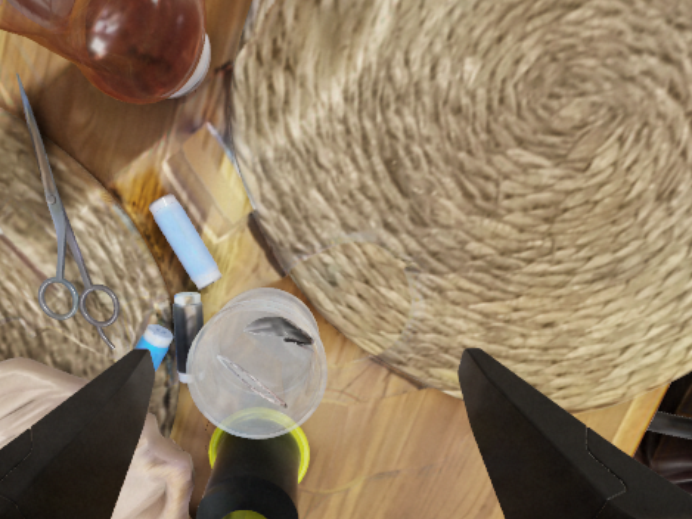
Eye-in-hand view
viewer distance to the long silver scissors at (64, 233)	9.0 inches.
farther object (the point at (279, 16) | the black thread cone at (263, 507))	The point at (279, 16).
the light blue thread spool at (194, 264) distance from viewpoint	9.1 inches.
